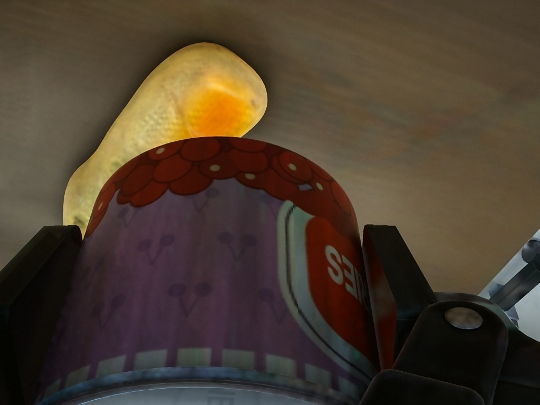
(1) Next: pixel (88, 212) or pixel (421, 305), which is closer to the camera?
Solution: pixel (421, 305)
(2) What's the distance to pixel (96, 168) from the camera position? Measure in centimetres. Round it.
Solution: ~20cm
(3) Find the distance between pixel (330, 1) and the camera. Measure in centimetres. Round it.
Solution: ~18cm
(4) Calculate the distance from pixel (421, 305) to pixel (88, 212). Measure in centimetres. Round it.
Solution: ~14cm
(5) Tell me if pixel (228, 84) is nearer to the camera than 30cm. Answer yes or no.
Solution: yes
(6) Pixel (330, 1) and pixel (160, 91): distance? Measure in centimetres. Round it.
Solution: ~6cm
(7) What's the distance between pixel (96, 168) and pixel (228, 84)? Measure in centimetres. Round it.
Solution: ~6cm
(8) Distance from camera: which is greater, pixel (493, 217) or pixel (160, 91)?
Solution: pixel (493, 217)
